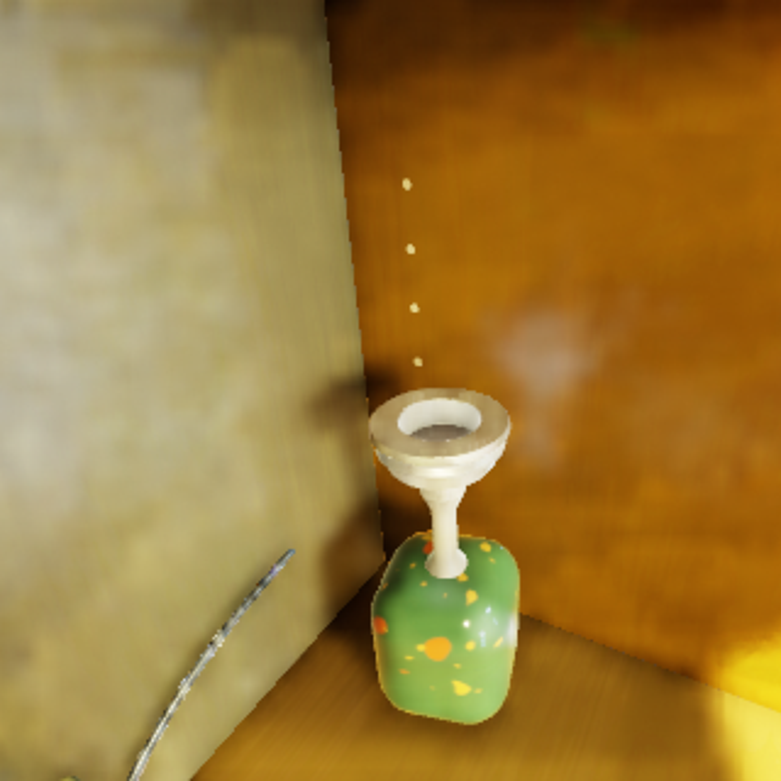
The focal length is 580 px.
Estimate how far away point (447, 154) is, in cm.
26.9
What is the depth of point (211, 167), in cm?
23.0
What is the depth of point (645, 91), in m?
0.222
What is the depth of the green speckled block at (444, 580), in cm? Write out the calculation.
True span ≈ 16.9 cm
Edges: (442, 388), (446, 719)
Apparent span = √((446 - 442)² + (719 - 388)²) = 331 px
Distance from the camera = focal length · true span / apparent span = 580 · 16.9 / 331 = 29.6 cm
